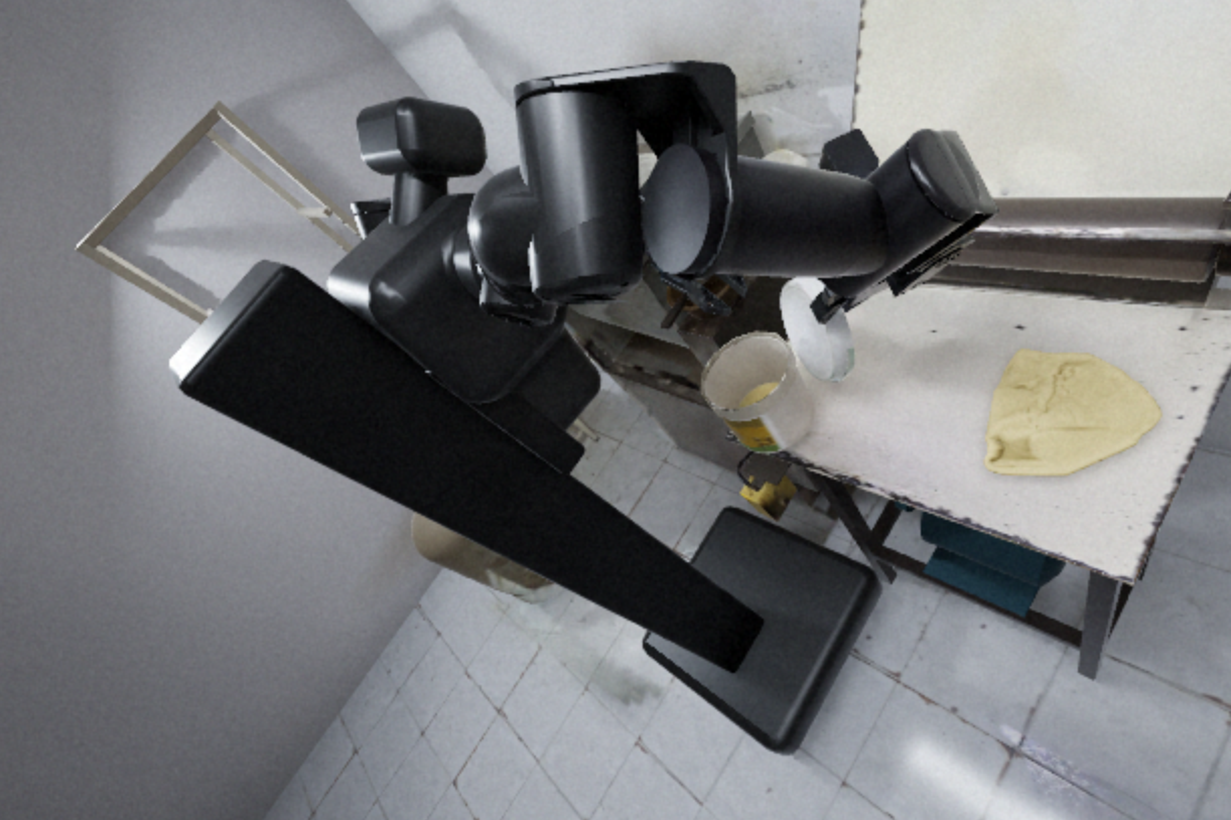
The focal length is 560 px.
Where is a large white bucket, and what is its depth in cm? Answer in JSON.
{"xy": [718, 379], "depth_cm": 96.0}
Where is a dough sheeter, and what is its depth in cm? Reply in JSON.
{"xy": [1026, 254], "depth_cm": 75.6}
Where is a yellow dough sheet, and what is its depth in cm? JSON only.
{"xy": [1074, 414], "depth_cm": 72.9}
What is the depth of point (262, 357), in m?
0.624
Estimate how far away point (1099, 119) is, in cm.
76.3
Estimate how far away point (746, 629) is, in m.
1.557
